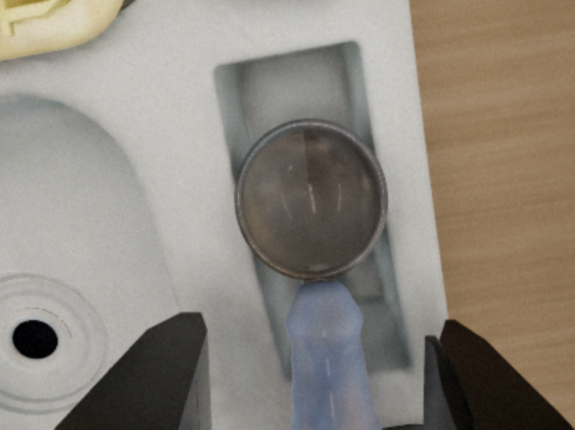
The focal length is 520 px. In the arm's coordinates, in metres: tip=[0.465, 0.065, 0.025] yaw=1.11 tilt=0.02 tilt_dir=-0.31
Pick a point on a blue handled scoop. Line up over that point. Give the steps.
Blue handled scoop: at (288, 215)
Going straight down, the gripper lands at: (311, 311)
Offset right in the picture ≈ -0.005 m
Offset up in the picture ≈ 0.015 m
Picture right, in the arm's axes = (cos(yaw), sin(yaw)) = (cos(1.11), sin(1.11)) = (0.445, 0.896)
Picture up, in the arm's axes = (-sin(yaw), cos(yaw)) = (-0.896, 0.445)
Move = offset right * picture right + offset up * picture up = -0.005 * (0.445, 0.896) + 0.015 * (-0.896, 0.445) = (-0.016, 0.002) m
New position = tip + move = (0.465, 0.065) + (-0.016, 0.002) = (0.449, 0.067) m
Length of the move = sqrt((-0.016)^2 + 0.002^2) = 0.016 m
Already lined up (within 0.02 m)? 0.016 < 0.02, so yes
